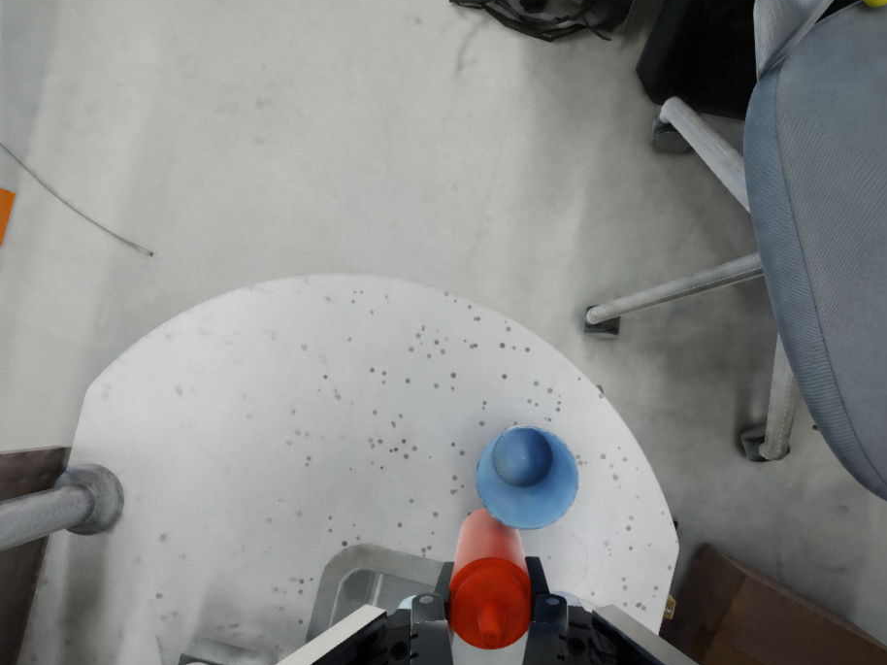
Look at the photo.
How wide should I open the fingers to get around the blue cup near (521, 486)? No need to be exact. Maybe 5 cm.
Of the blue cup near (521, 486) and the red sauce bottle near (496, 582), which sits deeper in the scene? The blue cup is deeper.
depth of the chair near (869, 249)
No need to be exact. Roughly 38 cm.
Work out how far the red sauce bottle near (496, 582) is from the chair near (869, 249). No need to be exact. Close to 42 cm.
